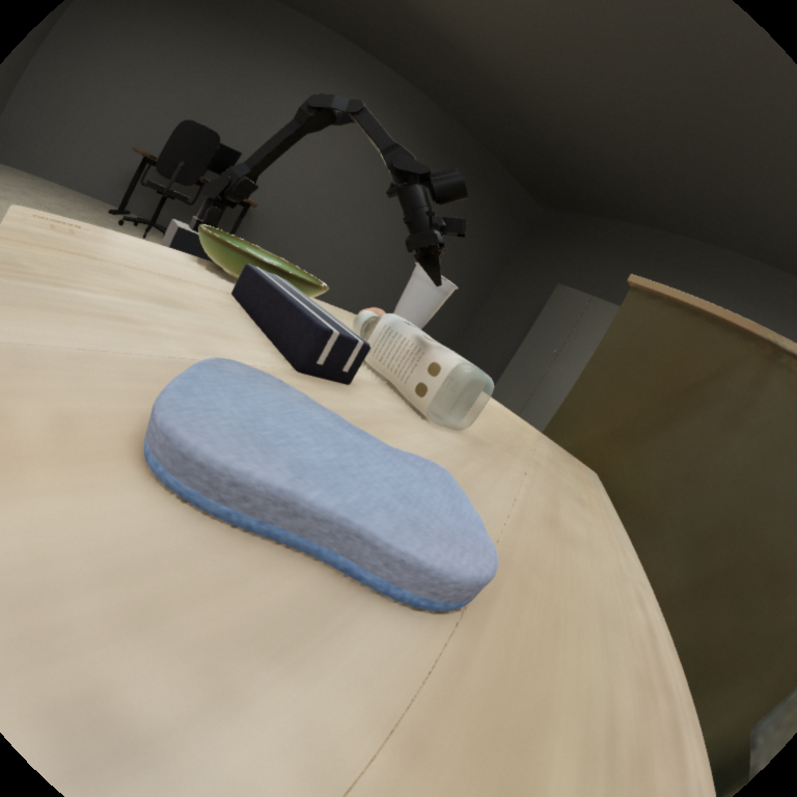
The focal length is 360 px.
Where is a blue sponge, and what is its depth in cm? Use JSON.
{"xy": [215, 416], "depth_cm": 9.1}
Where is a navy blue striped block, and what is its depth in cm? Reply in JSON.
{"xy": [295, 317], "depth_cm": 23.2}
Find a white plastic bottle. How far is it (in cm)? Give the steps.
Pixel: (419, 382)
Edges: (403, 396), (439, 343)
Apparent size = sqrt((439 - 403)**2 + (396 - 343)**2) = 64 px
Actual size ~ 5.5 cm
Depth = focal length * actual size / apparent size = 360 * 5.5 / 64 = 30.9 cm
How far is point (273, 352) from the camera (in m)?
0.230
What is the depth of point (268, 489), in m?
0.082
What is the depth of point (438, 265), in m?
0.638
